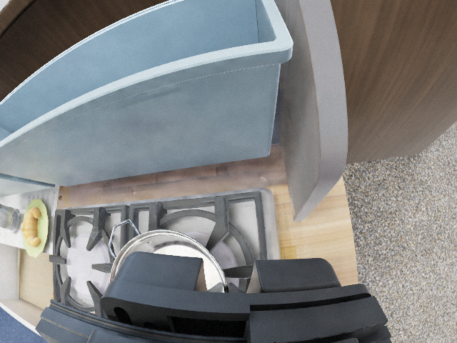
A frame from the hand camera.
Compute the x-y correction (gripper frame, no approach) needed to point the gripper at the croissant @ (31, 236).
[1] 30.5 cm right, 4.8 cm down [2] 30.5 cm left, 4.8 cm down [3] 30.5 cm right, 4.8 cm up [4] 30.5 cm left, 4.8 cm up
[2]
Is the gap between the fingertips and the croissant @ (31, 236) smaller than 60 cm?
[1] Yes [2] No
[1]
